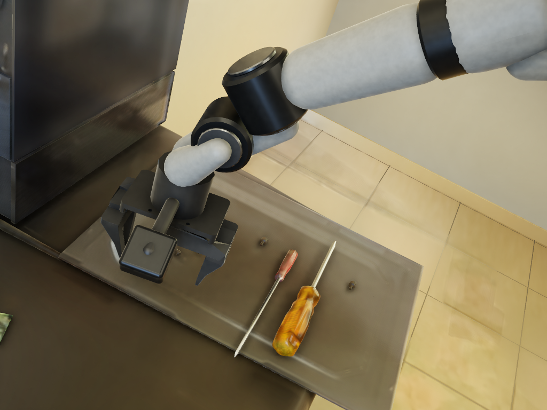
Input: Depth reading at the red handled screwdriver seen at (290, 261) in cm? Round it. Leave out the unit.
Output: 80
Input: Depth to the orange handled screwdriver seen at (287, 334), please. Measure in cm. Round it. Leave out the unit.
Output: 68
Input: between the spot at (352, 97) and the spot at (145, 380) which is further from camera
Output: spot at (145, 380)
Input: Find the depth of the spot at (181, 131). Measure in cm. Round it. Leave out the unit.
Output: 173
